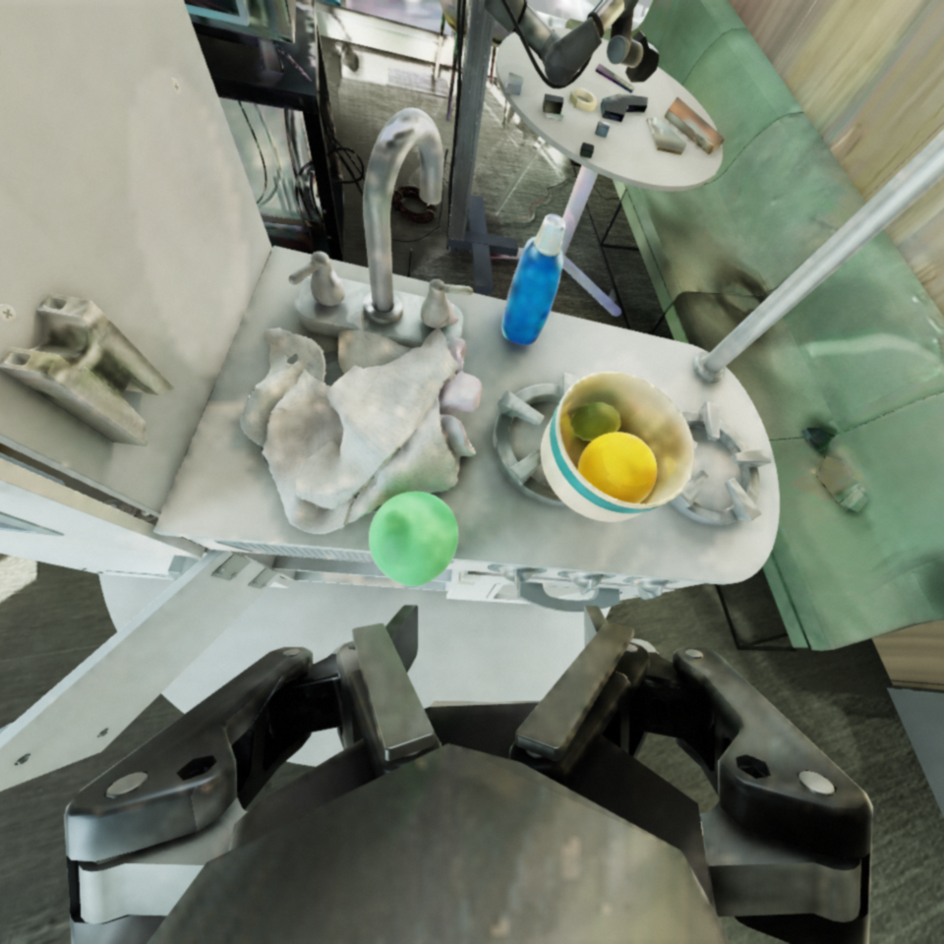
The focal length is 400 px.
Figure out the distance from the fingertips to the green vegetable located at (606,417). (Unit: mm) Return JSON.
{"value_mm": 219}
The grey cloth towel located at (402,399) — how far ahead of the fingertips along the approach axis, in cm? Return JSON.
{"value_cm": 15.0}
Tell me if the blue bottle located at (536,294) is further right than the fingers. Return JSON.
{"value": true}
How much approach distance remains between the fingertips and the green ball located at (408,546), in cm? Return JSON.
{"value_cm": 9.2}
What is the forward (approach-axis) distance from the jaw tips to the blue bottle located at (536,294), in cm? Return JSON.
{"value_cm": 20.5}
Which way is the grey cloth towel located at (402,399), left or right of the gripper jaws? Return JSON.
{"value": "left"}
